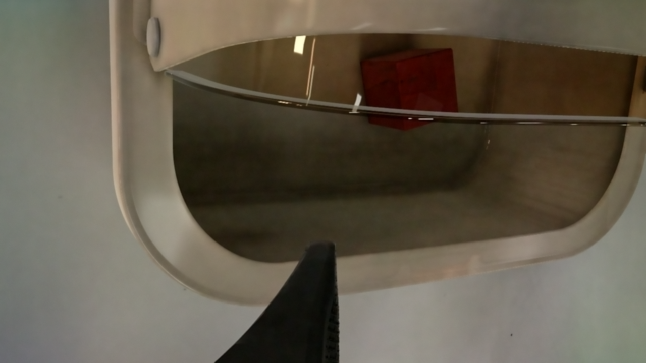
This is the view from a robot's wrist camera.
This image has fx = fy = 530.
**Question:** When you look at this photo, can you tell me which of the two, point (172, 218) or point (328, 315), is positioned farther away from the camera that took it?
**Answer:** Point (172, 218)

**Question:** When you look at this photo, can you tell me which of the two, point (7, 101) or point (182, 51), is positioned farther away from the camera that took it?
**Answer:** Point (7, 101)

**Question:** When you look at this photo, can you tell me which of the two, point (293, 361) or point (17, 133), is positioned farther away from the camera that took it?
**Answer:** Point (17, 133)

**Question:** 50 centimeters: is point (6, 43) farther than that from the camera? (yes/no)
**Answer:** No

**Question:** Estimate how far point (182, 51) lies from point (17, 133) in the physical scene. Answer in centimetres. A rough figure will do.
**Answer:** 20 centimeters

